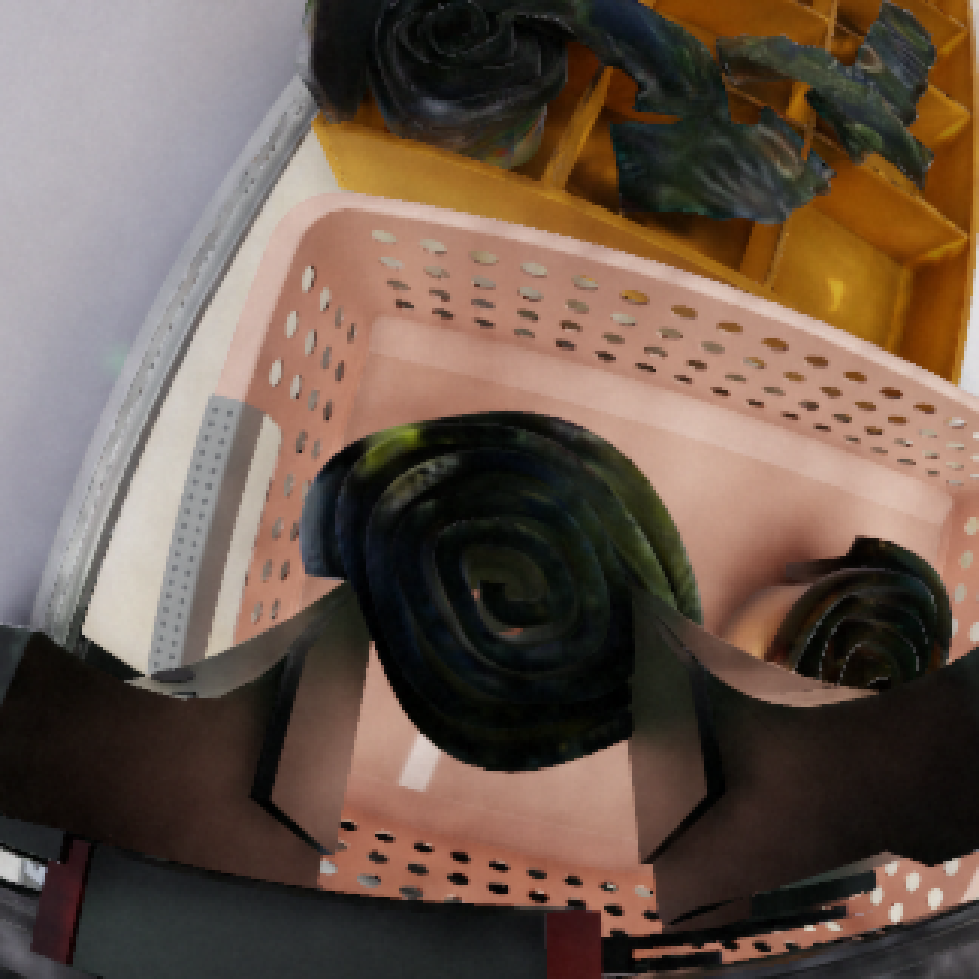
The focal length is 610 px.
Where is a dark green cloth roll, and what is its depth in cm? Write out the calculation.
Position in the image: (418, 542)
Edges: (404, 423), (627, 739)
Span in the image = sqrt((627 - 404)^2 + (739 - 423)^2) = 387 px
True span ≈ 8.5 cm
Depth = focal length * true span / span in the image = 610 * 8.5 / 387 = 13.4 cm
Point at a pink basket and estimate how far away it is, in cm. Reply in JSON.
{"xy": [805, 475], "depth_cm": 22.1}
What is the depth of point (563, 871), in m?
0.21
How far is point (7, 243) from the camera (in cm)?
17.9
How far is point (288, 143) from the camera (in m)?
0.28
